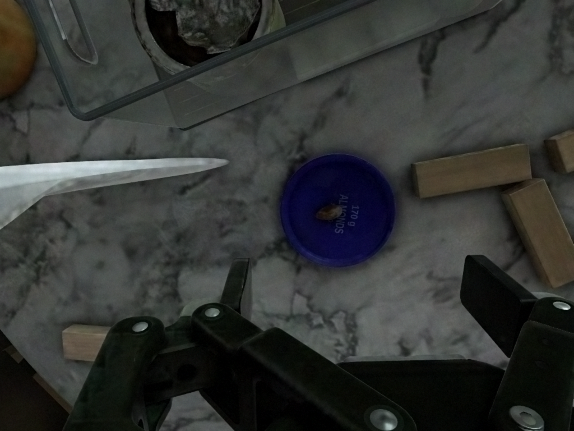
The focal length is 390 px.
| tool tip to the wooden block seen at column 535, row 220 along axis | 97 mm |
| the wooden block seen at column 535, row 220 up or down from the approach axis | down |
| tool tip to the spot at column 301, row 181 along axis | 136 mm |
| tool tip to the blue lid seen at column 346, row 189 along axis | 130 mm |
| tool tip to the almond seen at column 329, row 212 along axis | 121 mm |
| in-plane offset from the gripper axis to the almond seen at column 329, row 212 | right by 8 mm, down by 16 mm |
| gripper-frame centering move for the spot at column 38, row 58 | left by 219 mm, up by 94 mm |
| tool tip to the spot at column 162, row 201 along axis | 152 mm |
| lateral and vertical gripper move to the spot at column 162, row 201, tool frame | left by 124 mm, down by 16 mm |
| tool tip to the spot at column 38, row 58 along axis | 184 mm |
